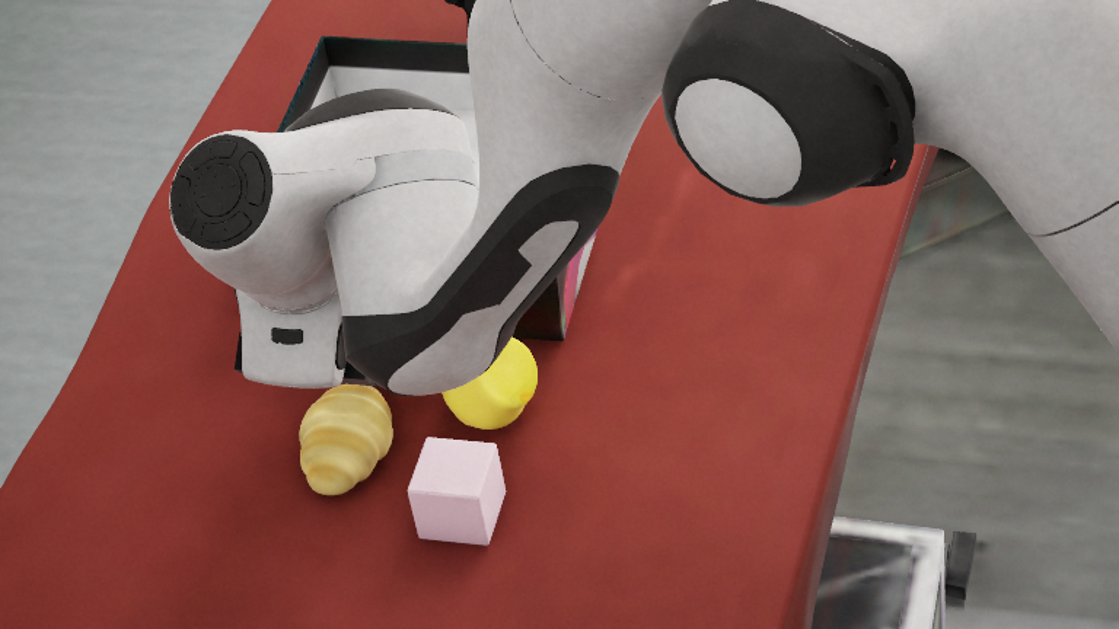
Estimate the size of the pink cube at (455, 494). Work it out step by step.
Physical size ≈ 6.9 cm
Edge pixels: (451, 541), (461, 439)
Size in pixels = √((461 − 451)² + (541 − 439)²) = 102 px
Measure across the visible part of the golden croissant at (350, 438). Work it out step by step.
Physical size ≈ 6.4 cm
Edge pixels: (300, 441), (391, 437)
Size in pixels = √((391 − 300)² + (441 − 437)²) = 91 px
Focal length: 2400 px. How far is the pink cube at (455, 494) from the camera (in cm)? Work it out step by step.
Depth = focal length × physical size ÷ size in pixels = 2400 × 6.9 ÷ 102 = 162.4 cm
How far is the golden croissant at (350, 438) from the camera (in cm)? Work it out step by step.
Depth = focal length × physical size ÷ size in pixels = 2400 × 6.4 ÷ 91 = 168.8 cm
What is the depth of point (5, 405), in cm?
286.5
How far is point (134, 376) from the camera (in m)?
1.777
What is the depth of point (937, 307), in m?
2.797
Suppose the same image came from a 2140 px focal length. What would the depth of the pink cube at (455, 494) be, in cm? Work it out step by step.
Depth = focal length × physical size ÷ size in pixels = 2140 × 6.9 ÷ 102 = 144.8 cm
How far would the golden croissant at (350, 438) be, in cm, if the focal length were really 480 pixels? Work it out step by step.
Depth = focal length × physical size ÷ size in pixels = 480 × 6.4 ÷ 91 = 33.8 cm
